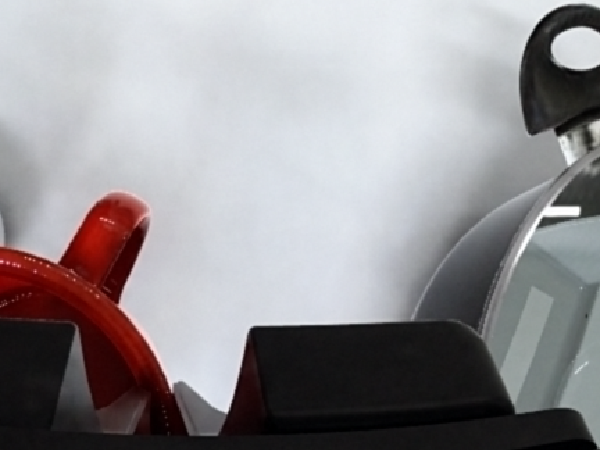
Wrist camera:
[request] Which of the surface at column 75, row 321 and the black cooking pot at pixel column 574, row 110 is at the greater distance from the camera? Answer in a sentence.
[reply] In this photo, of the surface at column 75, row 321 and the black cooking pot at pixel column 574, row 110, the more distant one is the black cooking pot at pixel column 574, row 110.
[request] Camera-to-surface at column 160, row 13 range? Answer in a sentence.
[reply] The scene depth at the surface at column 160, row 13 is 369 mm.
[request] Going by depth from the camera, is the surface at column 289, row 204 the nearer one relative to the surface at column 124, row 384? Return a boolean.
[reply] false
[request] Would you say the surface at column 15, row 406 or the surface at column 135, row 88 is farther from the camera? Answer in a sentence.
[reply] Between the surface at column 15, row 406 and the surface at column 135, row 88, the more distant from the lens is the surface at column 135, row 88.
[request] distance from camera to the surface at column 134, row 361? Answer in a sentence.
[reply] In camera coordinates, the surface at column 134, row 361 has a depth of 141 mm.
